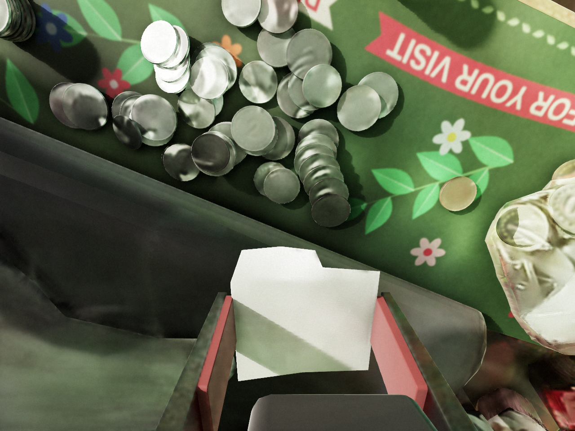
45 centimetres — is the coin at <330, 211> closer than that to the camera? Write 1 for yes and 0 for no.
1

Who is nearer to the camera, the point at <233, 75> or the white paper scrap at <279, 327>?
The white paper scrap at <279, 327>

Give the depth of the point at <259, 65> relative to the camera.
15.7 centimetres

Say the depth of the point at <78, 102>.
16.1 centimetres

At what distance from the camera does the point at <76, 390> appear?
17.6 centimetres

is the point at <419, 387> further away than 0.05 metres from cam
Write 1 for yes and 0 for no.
1

